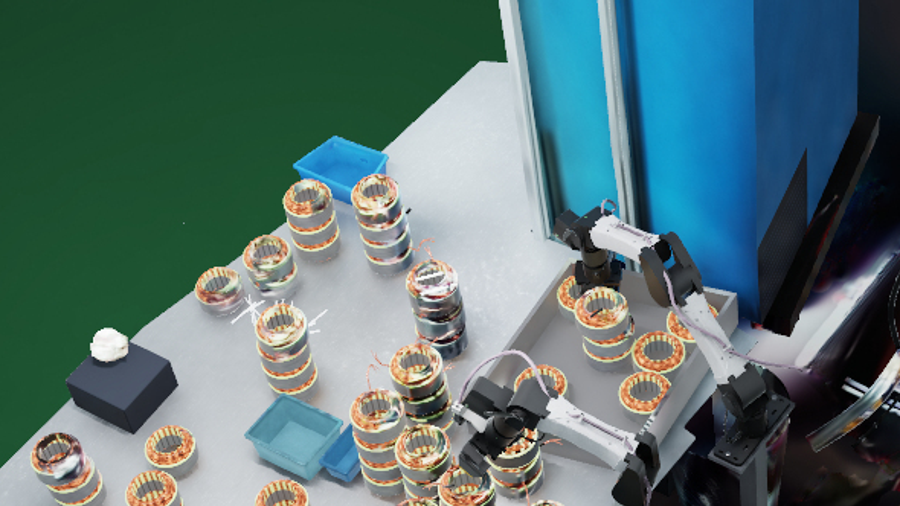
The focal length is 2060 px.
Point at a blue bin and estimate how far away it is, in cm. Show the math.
Location: (281, 442)
Endpoints: (259, 417), (326, 450)
Apparent size = sqrt((326 - 259)**2 + (450 - 417)**2) = 75 px
Real size ~ 16.9 cm
Distance from the camera = focal length * real size / apparent size = 2060 * 16.9 / 75 = 464.2 cm
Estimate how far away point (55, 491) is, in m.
4.414
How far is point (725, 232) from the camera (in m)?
4.317
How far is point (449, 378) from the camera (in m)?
4.562
